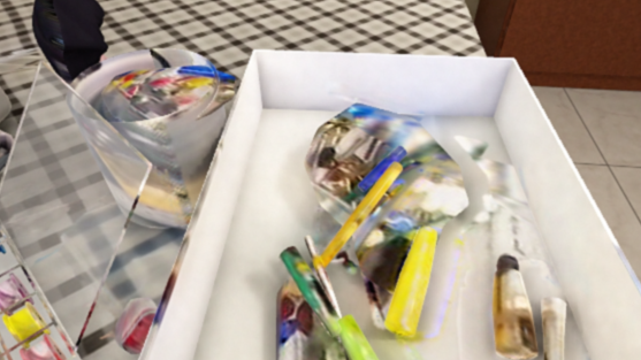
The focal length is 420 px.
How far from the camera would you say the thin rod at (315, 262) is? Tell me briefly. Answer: Close to 222 mm.
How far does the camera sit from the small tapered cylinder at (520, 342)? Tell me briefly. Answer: Looks like 190 mm.
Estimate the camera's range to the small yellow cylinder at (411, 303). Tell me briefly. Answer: Approximately 212 mm.
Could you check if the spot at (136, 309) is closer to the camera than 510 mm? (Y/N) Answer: Y
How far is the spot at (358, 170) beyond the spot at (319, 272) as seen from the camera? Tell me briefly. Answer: By about 57 mm.
